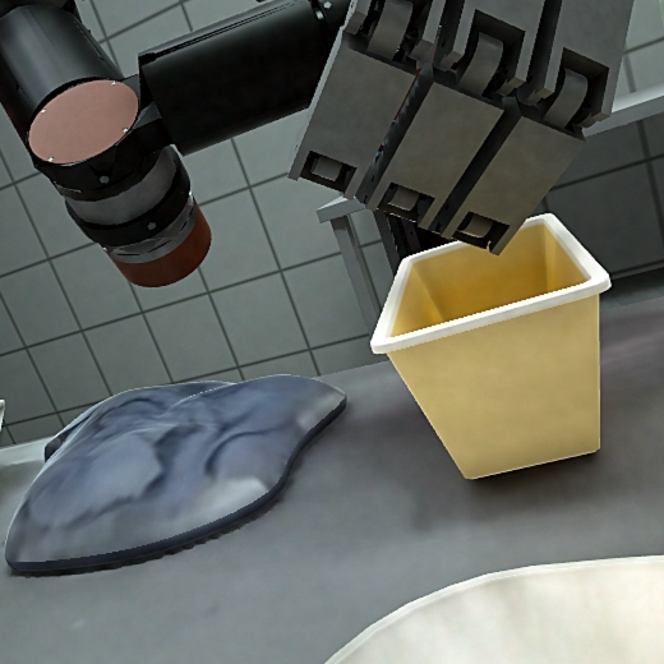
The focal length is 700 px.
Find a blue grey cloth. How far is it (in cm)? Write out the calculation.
Position in the image: (197, 447)
Edges: (24, 495), (315, 437)
Size in the image = √((315 − 24)² + (495 − 437)²) = 297 px
Physical size ≈ 12.7 cm
Distance from the camera = focal length × physical size ÷ size in the image = 700 × 12.7 ÷ 297 = 29.9 cm
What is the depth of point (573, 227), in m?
2.132
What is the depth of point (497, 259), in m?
0.324
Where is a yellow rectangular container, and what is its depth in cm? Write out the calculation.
Position in the image: (494, 396)
Edges: (406, 383), (598, 323)
Size in the image = √((598 − 406)² + (383 − 323)²) = 201 px
Physical size ≈ 5.9 cm
Distance from the camera = focal length × physical size ÷ size in the image = 700 × 5.9 ÷ 201 = 20.5 cm
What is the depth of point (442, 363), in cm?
21.2
